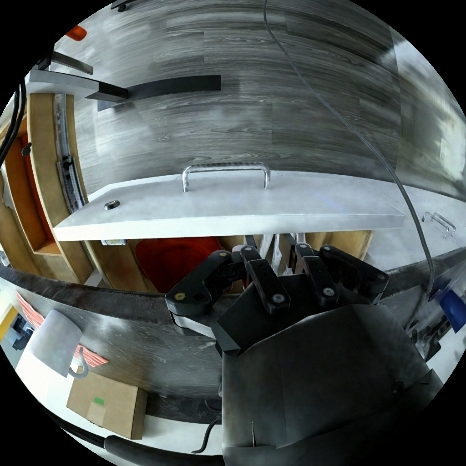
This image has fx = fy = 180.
Q1. how about the spot at <107, 197>, up or down from the gripper's centerline in the gripper cam?
A1. Up

Q2. Estimate the left/right move needed to align the gripper with the spot at <124, 255>. A rough figure will do.
A2. 0.21 metres left

Q3. If I wanted my jaws lined up with the spot at <107, 197>, how far would I slide sideways? A rough figure will do.
A3. 0.23 metres left

